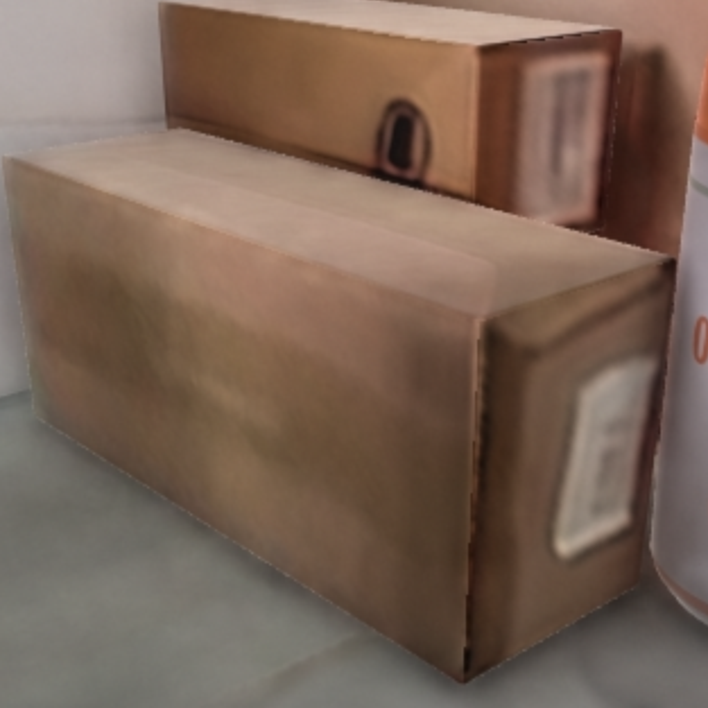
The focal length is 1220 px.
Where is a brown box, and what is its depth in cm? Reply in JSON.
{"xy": [376, 322], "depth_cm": 32.9}
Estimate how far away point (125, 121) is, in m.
0.55
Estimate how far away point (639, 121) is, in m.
0.46
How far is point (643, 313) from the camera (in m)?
0.35
